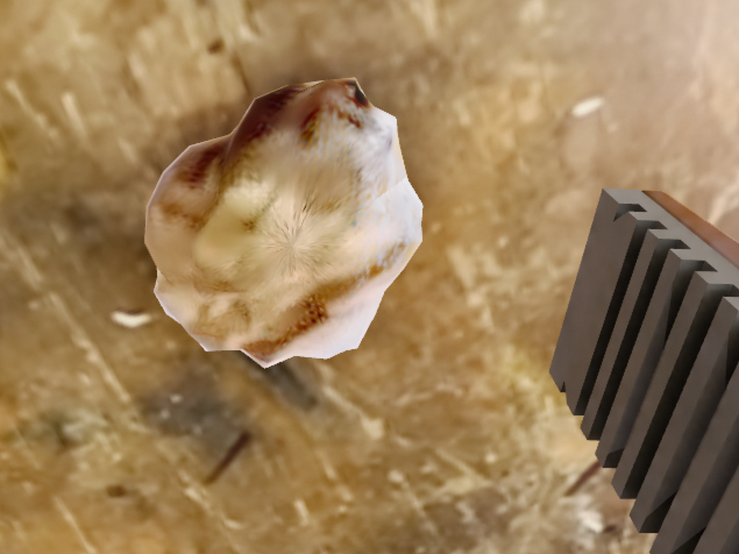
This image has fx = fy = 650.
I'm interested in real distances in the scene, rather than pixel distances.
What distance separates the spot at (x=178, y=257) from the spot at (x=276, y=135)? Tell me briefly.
They're about 2.2 cm apart.
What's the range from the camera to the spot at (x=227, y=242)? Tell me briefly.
Depth: 8.8 cm.
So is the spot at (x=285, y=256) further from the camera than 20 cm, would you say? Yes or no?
No
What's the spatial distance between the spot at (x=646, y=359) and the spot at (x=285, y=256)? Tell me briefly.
roughly 4.6 cm
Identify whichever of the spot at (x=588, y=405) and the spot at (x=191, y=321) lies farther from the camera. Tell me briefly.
The spot at (x=191, y=321), by depth.
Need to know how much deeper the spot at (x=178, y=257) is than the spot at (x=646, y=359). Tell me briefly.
Just about 2.8 cm.
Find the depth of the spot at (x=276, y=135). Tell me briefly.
8.6 cm or so.
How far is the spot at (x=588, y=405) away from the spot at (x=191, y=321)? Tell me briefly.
Somewhere around 5.6 cm.
